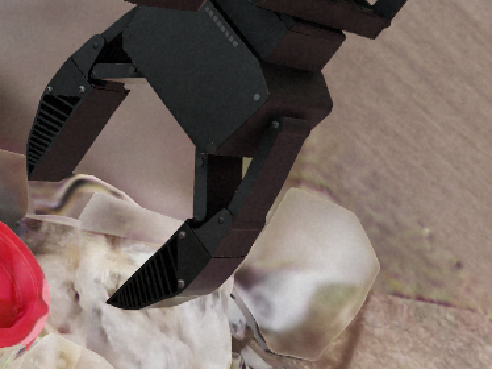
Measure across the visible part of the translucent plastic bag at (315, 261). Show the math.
Physical size ≈ 15.8 cm
Opposite edges: (264, 339), (349, 210)
Size in pixels = √((349 − 264)² + (339 − 210)²) = 154 px
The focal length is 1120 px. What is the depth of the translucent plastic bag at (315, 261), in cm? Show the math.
Depth = focal length × physical size / size in pixels = 1120 × 15.8 / 154 = 114.9 cm
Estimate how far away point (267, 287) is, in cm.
112.3
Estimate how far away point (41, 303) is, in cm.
58.2
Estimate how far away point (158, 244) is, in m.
1.01
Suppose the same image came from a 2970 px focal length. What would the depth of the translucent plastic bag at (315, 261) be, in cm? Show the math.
Depth = focal length × physical size / size in pixels = 2970 × 15.8 / 154 = 304.7 cm
